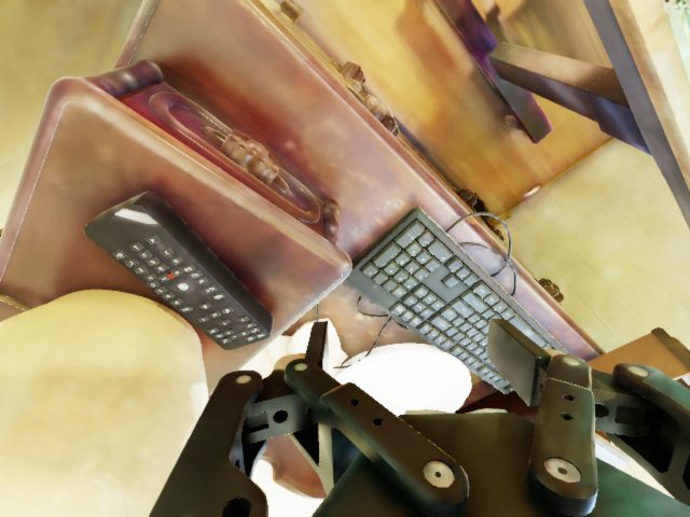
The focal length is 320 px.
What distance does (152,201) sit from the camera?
218mm

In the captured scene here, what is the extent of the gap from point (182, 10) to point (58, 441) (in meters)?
0.315

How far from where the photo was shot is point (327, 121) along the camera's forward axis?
1.048 feet

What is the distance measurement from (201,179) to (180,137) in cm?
4.4

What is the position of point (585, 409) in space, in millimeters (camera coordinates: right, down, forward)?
(62, 39, 82)

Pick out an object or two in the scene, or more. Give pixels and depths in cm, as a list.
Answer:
- black remote control [230, 320]: 28.1 cm

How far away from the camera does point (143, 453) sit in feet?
0.612

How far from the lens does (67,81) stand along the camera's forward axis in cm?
19.0

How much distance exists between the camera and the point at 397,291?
1.409ft

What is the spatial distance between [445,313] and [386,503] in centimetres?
42.4

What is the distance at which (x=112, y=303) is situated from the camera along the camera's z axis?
26.5cm

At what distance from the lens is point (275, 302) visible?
30.5 cm

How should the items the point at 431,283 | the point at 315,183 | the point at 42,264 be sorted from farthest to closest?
the point at 431,283, the point at 315,183, the point at 42,264

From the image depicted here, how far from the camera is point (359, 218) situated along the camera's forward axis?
0.390 meters

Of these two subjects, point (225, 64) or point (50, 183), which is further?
point (225, 64)

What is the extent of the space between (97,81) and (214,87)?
0.351ft

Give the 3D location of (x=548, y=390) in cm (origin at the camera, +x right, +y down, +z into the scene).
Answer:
(5.8, 3.7, 9.0)

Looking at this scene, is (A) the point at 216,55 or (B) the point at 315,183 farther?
(B) the point at 315,183
